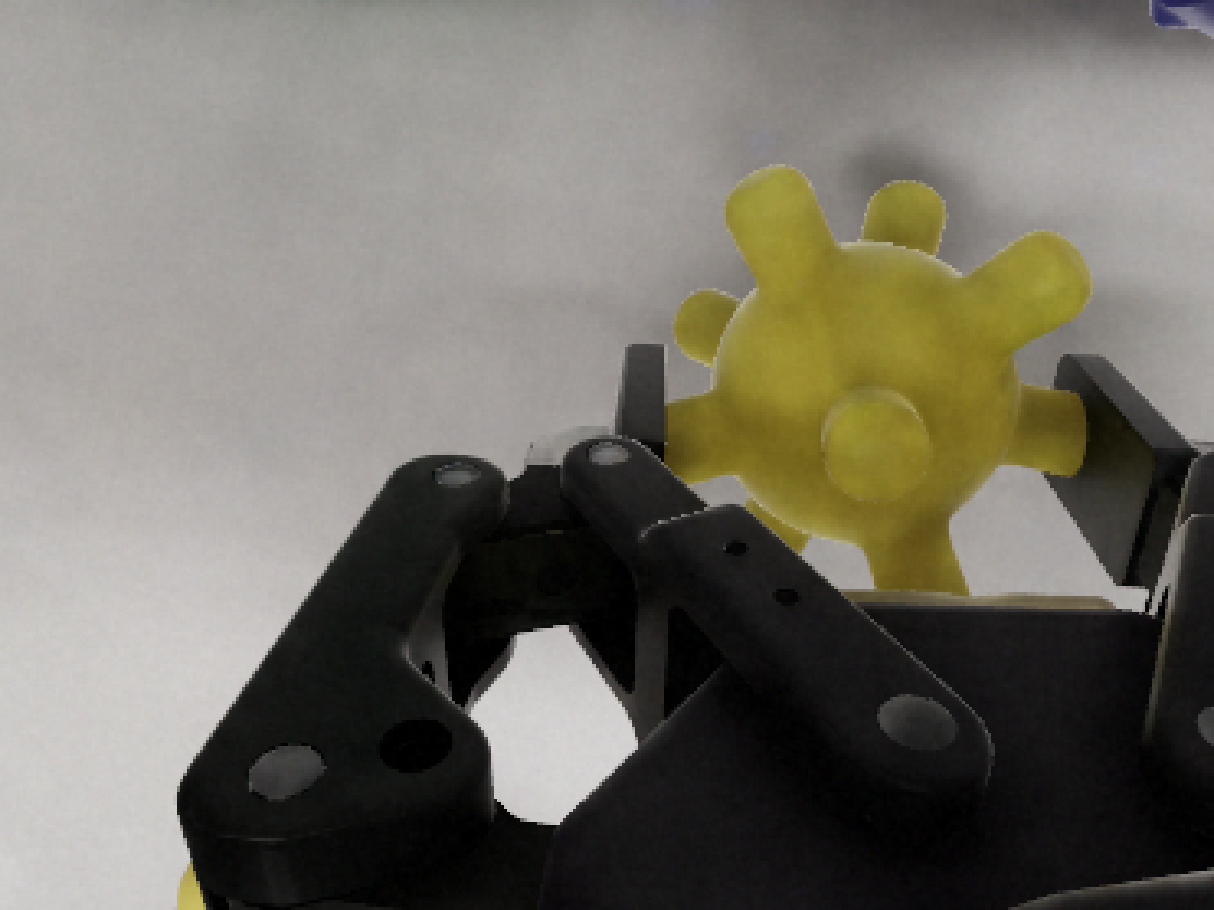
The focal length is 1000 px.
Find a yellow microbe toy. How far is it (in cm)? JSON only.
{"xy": [865, 410], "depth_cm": 12.5}
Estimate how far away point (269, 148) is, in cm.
19.8
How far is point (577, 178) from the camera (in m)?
0.198
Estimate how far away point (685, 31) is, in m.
0.185
